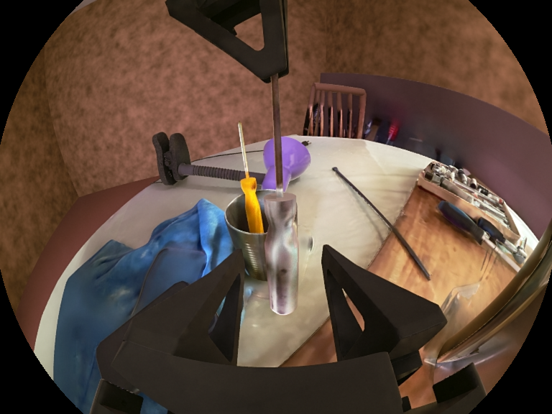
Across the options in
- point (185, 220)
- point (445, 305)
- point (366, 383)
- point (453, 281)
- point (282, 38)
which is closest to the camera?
point (366, 383)

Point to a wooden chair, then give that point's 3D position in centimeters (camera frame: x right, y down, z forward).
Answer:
[318,87], at (18.7, -53.3, 74.2)

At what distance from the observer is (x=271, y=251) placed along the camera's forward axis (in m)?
0.11

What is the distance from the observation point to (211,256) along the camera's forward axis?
20.9 cm

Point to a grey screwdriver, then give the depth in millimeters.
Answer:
(283, 287), 115 millimeters

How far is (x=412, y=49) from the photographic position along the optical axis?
0.85 m

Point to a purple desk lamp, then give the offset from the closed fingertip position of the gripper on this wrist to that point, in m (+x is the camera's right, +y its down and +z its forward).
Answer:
[178,167], offset (-0.221, -0.117, 0.278)

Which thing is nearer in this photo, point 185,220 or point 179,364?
point 179,364

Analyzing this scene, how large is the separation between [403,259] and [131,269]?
1.203ft

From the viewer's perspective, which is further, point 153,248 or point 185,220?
point 185,220

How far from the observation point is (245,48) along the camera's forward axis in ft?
0.25

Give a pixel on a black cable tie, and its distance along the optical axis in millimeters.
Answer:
(426,272), 186 millimeters

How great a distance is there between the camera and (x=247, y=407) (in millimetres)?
24

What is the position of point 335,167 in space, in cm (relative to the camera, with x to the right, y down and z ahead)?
(15.4, -10.4, 48.4)

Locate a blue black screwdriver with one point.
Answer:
(477,234)

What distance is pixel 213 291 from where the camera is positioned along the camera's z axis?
62 mm

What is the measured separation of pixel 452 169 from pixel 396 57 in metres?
1.29

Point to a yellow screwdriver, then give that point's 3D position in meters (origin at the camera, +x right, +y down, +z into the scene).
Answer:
(256,224), at (-0.023, 0.022, 0.237)

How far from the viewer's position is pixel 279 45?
7.3 cm

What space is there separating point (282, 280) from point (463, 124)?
1108 millimetres

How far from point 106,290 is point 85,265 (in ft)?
0.31

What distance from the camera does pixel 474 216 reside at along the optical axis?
0.27m

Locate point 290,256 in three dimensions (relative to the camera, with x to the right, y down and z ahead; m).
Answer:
(0.008, 0.028, 0.109)
